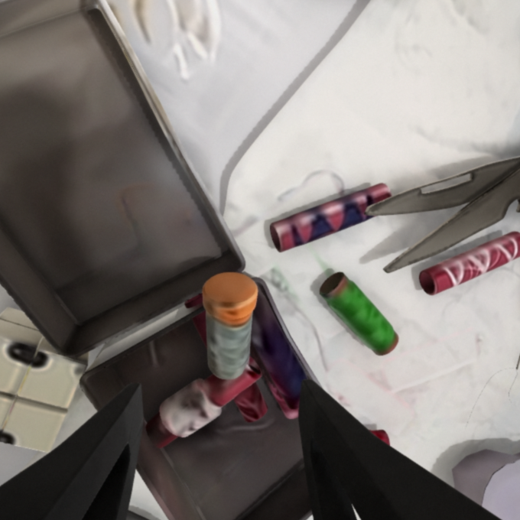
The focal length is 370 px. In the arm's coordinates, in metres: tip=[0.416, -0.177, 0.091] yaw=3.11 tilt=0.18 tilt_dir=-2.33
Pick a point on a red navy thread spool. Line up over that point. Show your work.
Red navy thread spool: pixel (332, 223)
Going straight down, the gripper lands at: (211, 336)
Gap right in the image ≈ 0.056 m
Gap up in the image ≈ 0.039 m
Image right, in the arm's axes = (cos(yaw), sin(yaw)) = (cos(3.11), sin(3.11)) = (-1.000, 0.032)
Image up, in the arm's axes = (-sin(yaw), cos(yaw)) = (-0.032, -1.000)
Move = gap right × image right + gap up × image up = 0.056 × (-1.000, 0.032) + 0.039 × (-0.032, -1.000) = (-0.057, -0.037) m
New position = tip + move = (0.416, -0.177) + (-0.057, -0.037) = (0.359, -0.214) m
Length of the move = √((-0.057)² + (-0.037)²) = 0.068 m
Lined up before the move (within 0.02 m)? 0.068 ≥ 0.02, so no
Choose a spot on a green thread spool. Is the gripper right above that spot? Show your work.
Green thread spool: pixel (361, 313)
Going straight down, the gripper lands at: (211, 336)
Gap right in the image ≈ 0.074 m
Gap up in the image ≈ -0.005 m (as if seen from straight overhead; perspective puts the point's pixel above the landing spot)
Image right, in the arm's axes = (cos(yaw), sin(yaw)) = (cos(3.11), sin(3.11)) = (-1.000, 0.032)
Image up, in the arm's axes = (-sin(yaw), cos(yaw)) = (-0.032, -1.000)
Move = gap right × image right + gap up × image up = 0.074 × (-1.000, 0.032) + (-0.005) × (-0.032, -1.000) = (-0.074, 0.007) m
New position = tip + move = (0.416, -0.177) + (-0.074, 0.007) = (0.342, -0.170) m
Length of the move = √((-0.074)² + 0.007²) = 0.074 m
Lined up (within 0.02 m)? 0.074 ≥ 0.02, so no
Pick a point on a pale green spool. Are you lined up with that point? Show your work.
Pale green spool: pixel (233, 300)
Going straight down, the gripper lands at: (211, 336)
Gap right in the image ≈ 0.006 m
Gap up in the image ≈ 0.018 m
Image right, in the arm's axes = (cos(yaw), sin(yaw)) = (cos(3.11), sin(3.11)) = (-1.000, 0.032)
Image up, in the arm's axes = (-sin(yaw), cos(yaw)) = (-0.032, -1.000)
Move = gap right × image right + gap up × image up = 0.006 × (-1.000, 0.032) + 0.018 × (-0.032, -1.000) = (-0.007, -0.018) m
New position = tip + move = (0.416, -0.177) + (-0.007, -0.018) = (0.409, -0.195) m
Length of the move = √((-0.007)² + (-0.018)²) = 0.019 m
Lined up (within 0.02 m)? 0.019 < 0.02, so yes
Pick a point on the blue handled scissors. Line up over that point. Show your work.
Blue handled scissors: pixel (489, 183)
Going straight down, the gripper lands at: (211, 336)
Gap right in the image ≈ 0.133 m
Gap up in the image ≈ 0.059 m
Image right, in the arm's axes = (cos(yaw), sin(yaw)) = (cos(3.11), sin(3.11)) = (-1.000, 0.032)
Image up, in the arm's axes = (-sin(yaw), cos(yaw)) = (-0.032, -1.000)
Move = gap right × image right + gap up × image up = 0.133 × (-1.000, 0.032) + 0.059 × (-0.032, -1.000) = (-0.135, -0.055) m
New position = tip + move = (0.416, -0.177) + (-0.135, -0.055) = (0.281, -0.232) m
Length of the move = √((-0.135)² + (-0.055)²) = 0.146 m
Lined up before the move (within 0.02 m)? 0.146 ≥ 0.02, so no
